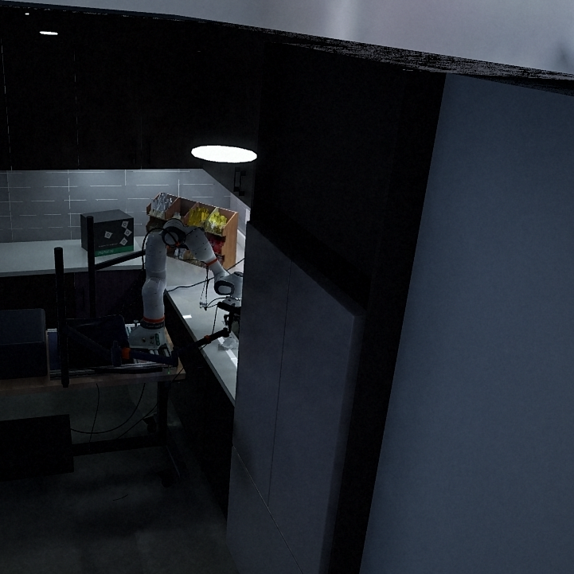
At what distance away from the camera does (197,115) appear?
4.55 m

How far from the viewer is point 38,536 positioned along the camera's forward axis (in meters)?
3.30

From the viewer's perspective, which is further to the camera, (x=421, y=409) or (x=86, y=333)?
(x=86, y=333)

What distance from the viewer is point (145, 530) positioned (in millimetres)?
3406

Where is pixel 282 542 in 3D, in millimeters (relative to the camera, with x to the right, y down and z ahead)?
(-19, 1003, 2558)

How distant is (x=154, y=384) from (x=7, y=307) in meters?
1.13

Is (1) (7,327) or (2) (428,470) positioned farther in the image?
(1) (7,327)

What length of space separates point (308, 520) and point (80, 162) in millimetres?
3014

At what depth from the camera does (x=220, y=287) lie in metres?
3.49

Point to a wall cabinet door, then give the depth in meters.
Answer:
(39, 139), 4.206 meters

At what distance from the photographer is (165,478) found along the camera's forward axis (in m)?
3.67

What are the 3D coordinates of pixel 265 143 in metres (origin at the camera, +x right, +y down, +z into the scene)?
(-0.084, -0.561, 2.567)

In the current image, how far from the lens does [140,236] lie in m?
5.08

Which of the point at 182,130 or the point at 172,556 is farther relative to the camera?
the point at 182,130

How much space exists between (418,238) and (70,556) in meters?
2.47

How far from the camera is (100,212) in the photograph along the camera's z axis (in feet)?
15.50

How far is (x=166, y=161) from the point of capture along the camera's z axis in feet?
15.05

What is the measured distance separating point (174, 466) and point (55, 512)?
28.38 inches
